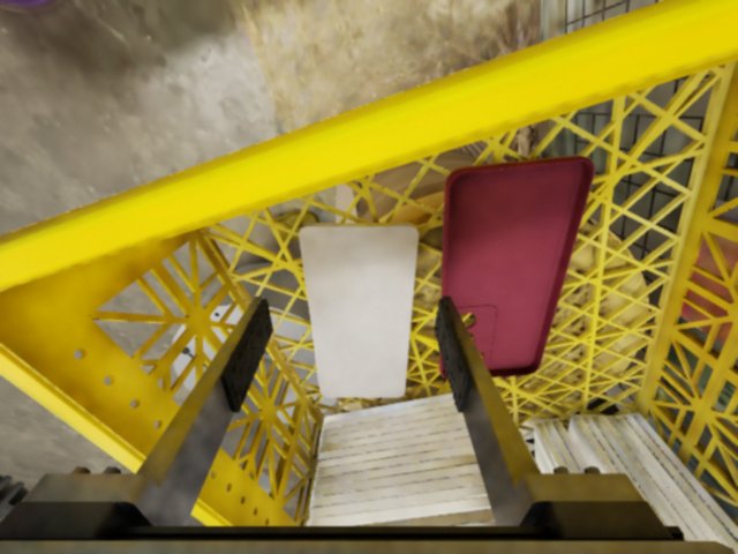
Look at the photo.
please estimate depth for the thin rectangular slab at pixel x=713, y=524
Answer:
It's 20.3 cm away.
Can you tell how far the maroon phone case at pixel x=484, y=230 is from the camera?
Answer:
Around 18.1 cm.
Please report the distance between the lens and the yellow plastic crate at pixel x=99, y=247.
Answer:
Estimated at 7.2 cm.
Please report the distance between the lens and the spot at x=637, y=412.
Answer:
Looks like 27.3 cm.
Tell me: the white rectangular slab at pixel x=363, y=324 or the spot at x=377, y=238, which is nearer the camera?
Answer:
The spot at x=377, y=238 is closer.
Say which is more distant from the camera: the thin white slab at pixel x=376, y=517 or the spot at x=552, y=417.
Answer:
The spot at x=552, y=417 lies farther out.
